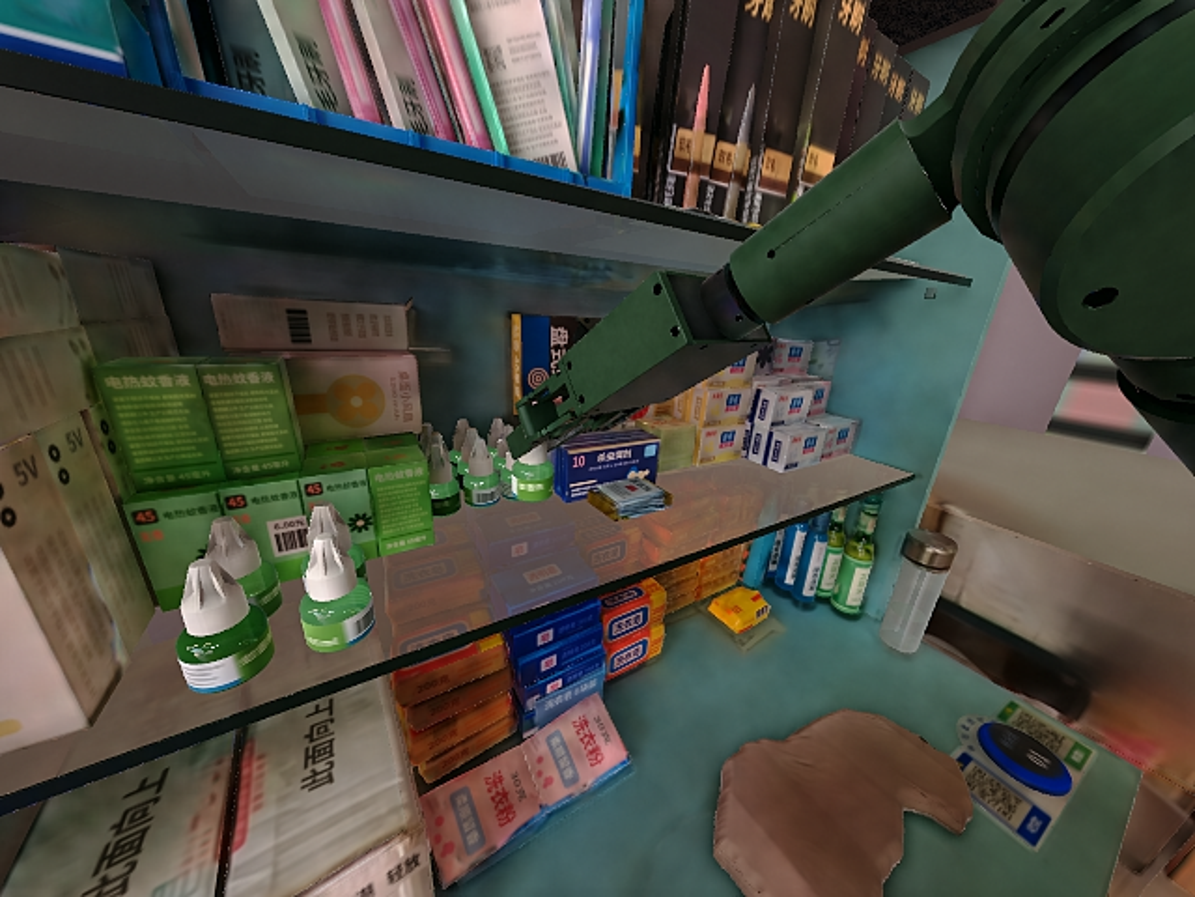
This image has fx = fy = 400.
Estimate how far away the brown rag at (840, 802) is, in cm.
43.3
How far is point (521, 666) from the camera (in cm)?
44.7
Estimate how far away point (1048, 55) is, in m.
0.09
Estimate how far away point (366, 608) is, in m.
0.27
